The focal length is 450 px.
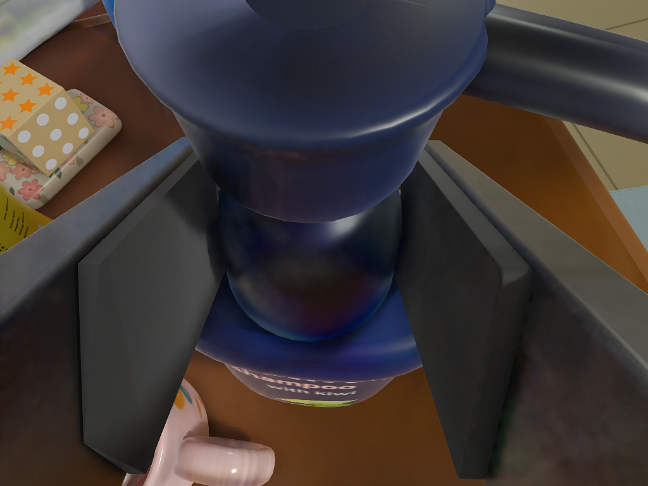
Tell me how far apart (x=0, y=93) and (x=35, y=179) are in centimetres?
6.8

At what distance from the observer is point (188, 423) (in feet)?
0.866

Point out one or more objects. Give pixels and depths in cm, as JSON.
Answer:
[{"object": "small patterned cube", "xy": [44, 121], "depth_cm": 34.0}]

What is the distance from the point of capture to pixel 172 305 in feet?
0.206

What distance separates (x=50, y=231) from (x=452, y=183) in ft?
0.166

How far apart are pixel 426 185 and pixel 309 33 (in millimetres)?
37

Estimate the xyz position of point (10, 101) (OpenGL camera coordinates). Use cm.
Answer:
(-23.1, 10.4, -33.3)

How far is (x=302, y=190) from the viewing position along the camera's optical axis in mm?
44

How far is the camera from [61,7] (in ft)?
1.405

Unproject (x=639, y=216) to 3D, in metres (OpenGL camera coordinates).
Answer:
(0.591, 0.050, -0.846)

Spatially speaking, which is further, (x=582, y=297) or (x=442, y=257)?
(x=442, y=257)

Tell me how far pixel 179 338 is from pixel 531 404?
0.154 ft

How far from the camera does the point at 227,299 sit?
0.100m

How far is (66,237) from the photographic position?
44mm

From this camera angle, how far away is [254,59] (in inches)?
1.45

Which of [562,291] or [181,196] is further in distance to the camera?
[181,196]

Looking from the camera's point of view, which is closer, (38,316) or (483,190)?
(38,316)

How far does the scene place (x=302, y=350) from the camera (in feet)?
0.317
